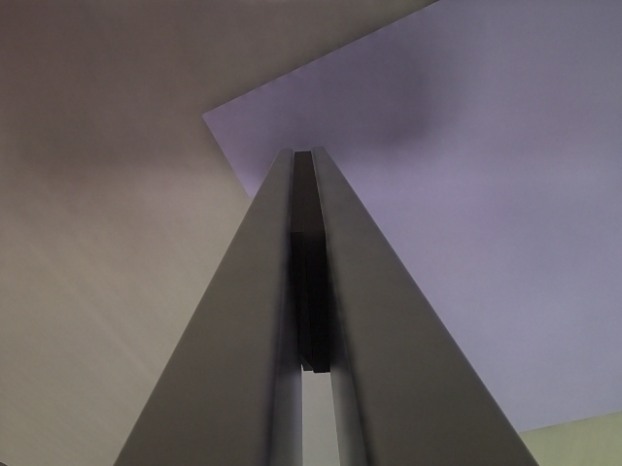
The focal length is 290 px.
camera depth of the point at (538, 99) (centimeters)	11.1
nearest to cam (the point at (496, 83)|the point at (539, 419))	point at (496, 83)
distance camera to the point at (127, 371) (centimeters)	17.8
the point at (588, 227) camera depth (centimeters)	13.9
